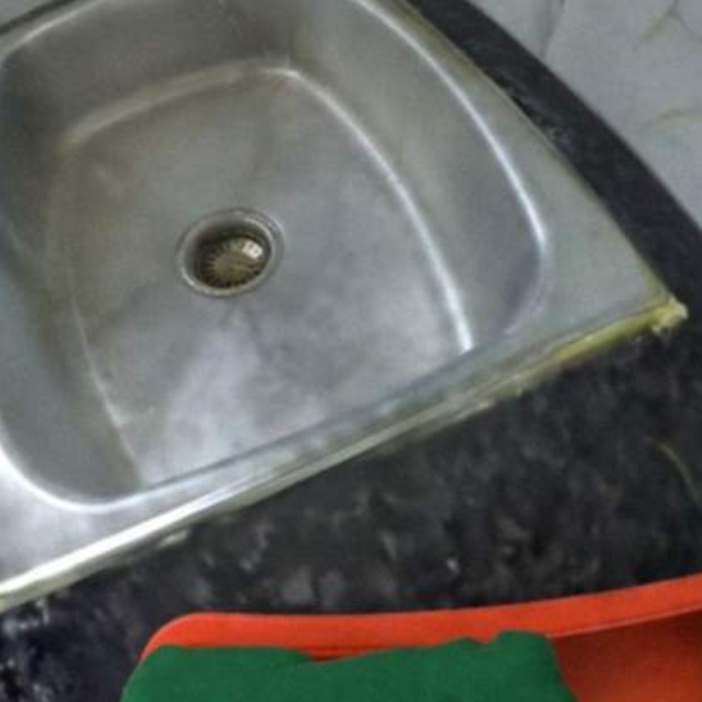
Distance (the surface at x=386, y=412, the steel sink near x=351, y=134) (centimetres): 43.1
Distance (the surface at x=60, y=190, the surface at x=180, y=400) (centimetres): 32.3
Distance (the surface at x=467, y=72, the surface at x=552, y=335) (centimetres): 24.8
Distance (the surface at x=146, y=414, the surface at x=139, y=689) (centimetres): 39.7
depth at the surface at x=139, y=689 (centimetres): 8.3
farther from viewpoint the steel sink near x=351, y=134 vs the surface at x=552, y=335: steel sink near x=351, y=134
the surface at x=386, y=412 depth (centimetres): 27.0
